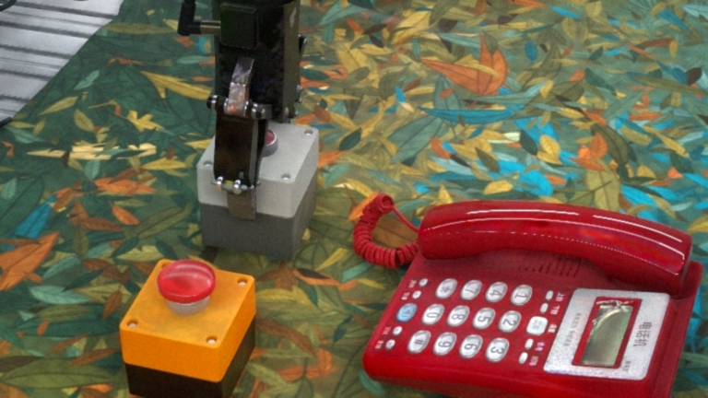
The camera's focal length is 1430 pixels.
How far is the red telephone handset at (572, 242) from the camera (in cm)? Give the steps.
Real span: about 19.6 cm
Edges: (422, 220), (691, 260)
Apparent span = sqrt((691 - 422)^2 + (260 - 220)^2) = 272 px
Depth = focal length * real span / apparent span = 1430 * 19.6 / 272 = 103.0 cm
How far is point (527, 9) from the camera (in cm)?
141.2
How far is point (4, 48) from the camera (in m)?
1.36
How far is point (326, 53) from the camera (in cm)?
134.5
